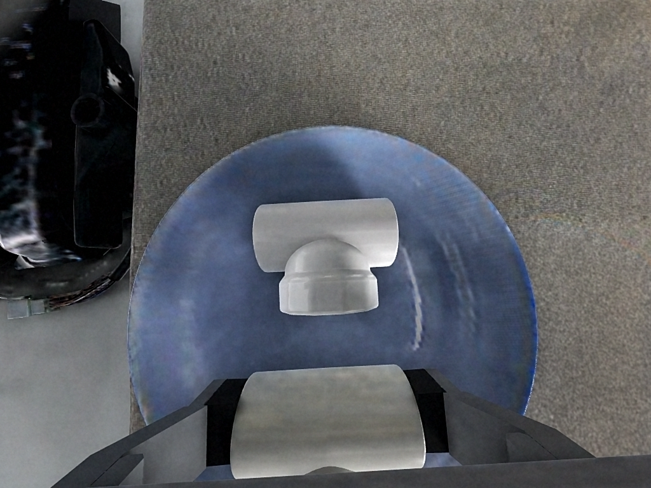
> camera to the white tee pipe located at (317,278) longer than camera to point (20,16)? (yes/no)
No
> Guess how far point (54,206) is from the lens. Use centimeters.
12.7 centimeters
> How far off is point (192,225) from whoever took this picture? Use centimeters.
10.4 centimeters
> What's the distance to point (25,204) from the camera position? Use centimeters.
12.1 centimeters
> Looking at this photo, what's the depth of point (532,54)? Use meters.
0.134 meters
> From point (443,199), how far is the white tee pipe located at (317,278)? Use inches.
3.3 inches
